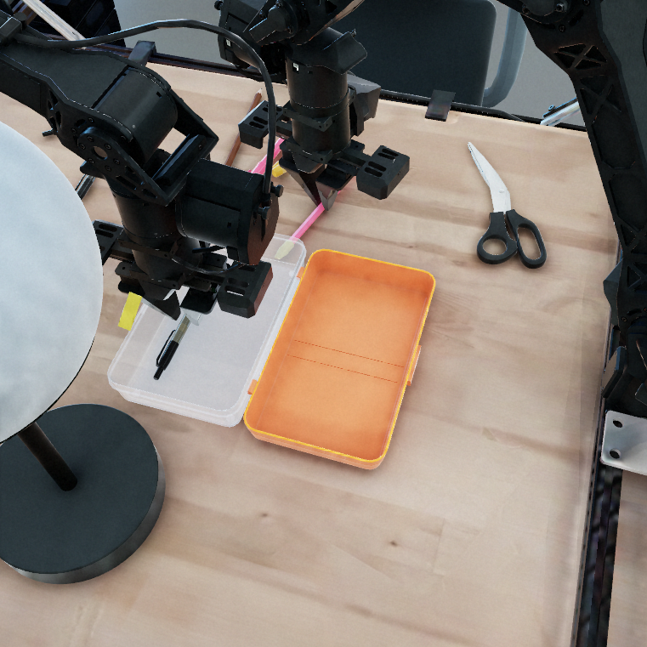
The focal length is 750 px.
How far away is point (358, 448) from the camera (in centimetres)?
66.2

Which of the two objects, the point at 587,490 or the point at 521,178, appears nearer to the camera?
the point at 587,490

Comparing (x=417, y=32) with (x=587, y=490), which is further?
(x=417, y=32)

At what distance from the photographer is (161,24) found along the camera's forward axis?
54.1 cm

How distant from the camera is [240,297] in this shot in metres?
0.644

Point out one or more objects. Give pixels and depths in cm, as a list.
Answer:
- black handled scissors (497,191): 83.0 cm
- pen (173,345): 72.3 cm

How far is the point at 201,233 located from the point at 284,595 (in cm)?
29.3

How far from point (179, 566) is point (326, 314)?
27.5cm

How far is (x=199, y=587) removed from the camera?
1.972 ft

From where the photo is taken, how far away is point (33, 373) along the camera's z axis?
0.367 m

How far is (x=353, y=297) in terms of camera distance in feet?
2.486

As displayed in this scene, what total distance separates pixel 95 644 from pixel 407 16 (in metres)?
1.420

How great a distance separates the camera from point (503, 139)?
0.887 m

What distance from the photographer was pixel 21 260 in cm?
34.7

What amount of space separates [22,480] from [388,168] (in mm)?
435

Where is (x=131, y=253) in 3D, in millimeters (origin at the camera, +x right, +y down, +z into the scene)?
(-174, -63, 677)

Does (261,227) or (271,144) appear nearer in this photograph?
(271,144)

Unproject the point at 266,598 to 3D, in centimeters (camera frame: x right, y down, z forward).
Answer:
(-4.5, 21.9, 59.4)
